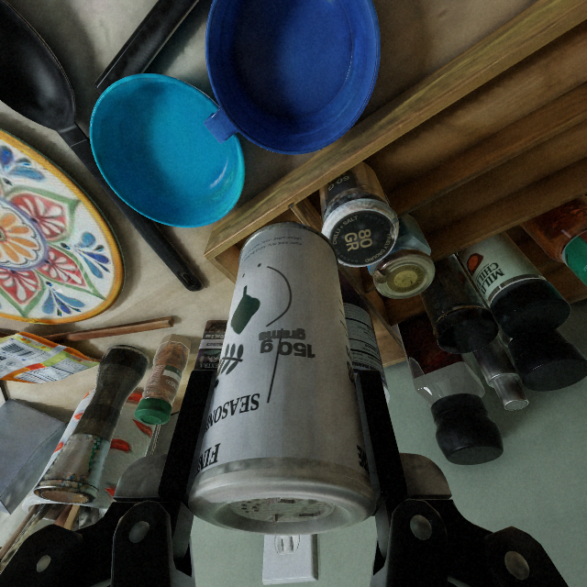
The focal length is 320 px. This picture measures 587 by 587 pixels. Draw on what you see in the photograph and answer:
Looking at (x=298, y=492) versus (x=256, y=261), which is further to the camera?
(x=256, y=261)

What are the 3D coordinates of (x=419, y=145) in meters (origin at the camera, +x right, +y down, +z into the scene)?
(0.106, -0.124, 0.268)

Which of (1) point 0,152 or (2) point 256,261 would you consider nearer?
(2) point 256,261

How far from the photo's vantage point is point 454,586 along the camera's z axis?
76 millimetres

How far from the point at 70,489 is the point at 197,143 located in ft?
1.242

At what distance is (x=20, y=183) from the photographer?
0.296 meters

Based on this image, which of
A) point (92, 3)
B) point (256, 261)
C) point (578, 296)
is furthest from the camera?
point (578, 296)

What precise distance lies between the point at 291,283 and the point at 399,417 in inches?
12.64

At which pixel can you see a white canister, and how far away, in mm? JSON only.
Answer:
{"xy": [290, 267], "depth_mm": 126}

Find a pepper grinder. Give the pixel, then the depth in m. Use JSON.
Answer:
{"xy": [109, 392], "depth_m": 0.432}

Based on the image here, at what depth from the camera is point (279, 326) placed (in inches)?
4.07

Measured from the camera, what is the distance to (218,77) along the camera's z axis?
0.215 m

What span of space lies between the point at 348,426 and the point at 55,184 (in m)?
0.335

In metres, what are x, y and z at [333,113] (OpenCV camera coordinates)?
(0.031, -0.140, 0.249)

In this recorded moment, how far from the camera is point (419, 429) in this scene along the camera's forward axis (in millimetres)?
354

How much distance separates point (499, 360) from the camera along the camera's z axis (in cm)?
28.3

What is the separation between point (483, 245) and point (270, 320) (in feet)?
0.895

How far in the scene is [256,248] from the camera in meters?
0.143

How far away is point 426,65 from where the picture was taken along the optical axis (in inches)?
9.40
